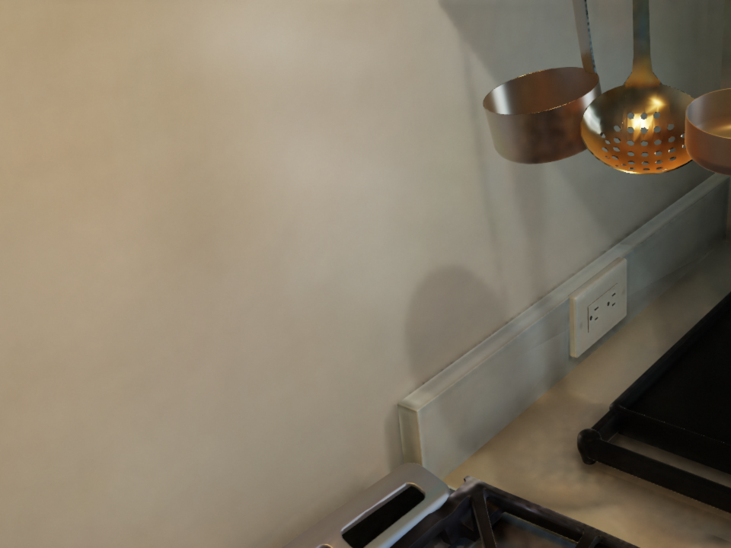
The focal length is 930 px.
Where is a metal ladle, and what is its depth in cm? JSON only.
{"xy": [523, 119], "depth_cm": 55.9}
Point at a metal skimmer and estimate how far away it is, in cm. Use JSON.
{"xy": [672, 104], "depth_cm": 56.5}
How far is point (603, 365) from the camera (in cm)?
106.0
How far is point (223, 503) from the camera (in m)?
0.709
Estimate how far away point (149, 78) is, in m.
0.581
